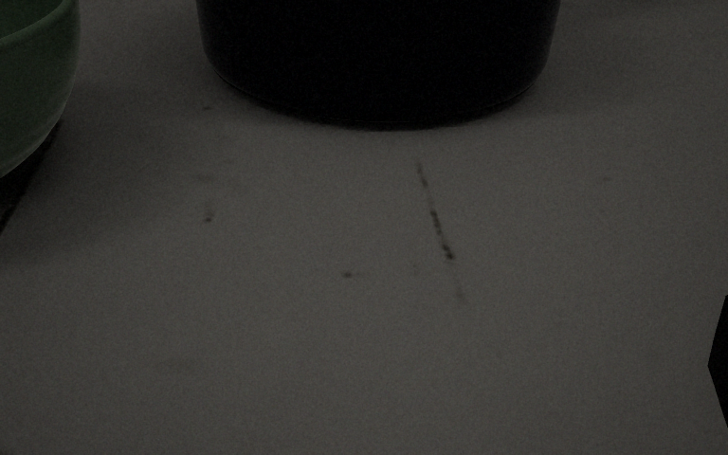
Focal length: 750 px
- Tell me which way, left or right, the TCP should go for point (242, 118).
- In this image, point (242, 118) sits on the gripper's left.
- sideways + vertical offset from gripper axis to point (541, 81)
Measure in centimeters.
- To center point (541, 81) on the tool axis, the gripper moves 8.1cm right and 3.1cm down.
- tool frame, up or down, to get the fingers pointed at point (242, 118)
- In the end effector's frame, the vertical direction toward point (242, 118) is down.
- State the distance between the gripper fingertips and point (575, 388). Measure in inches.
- From the fingertips, the distance to point (575, 388) comes to 4.0in.
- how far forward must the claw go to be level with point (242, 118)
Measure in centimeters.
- The axial distance from the jaws to point (242, 118) is 20.5cm.
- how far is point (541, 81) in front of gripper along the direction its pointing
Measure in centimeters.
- Along the gripper's pointing direction, point (541, 81) lies ahead of the fingertips by 25.1cm.
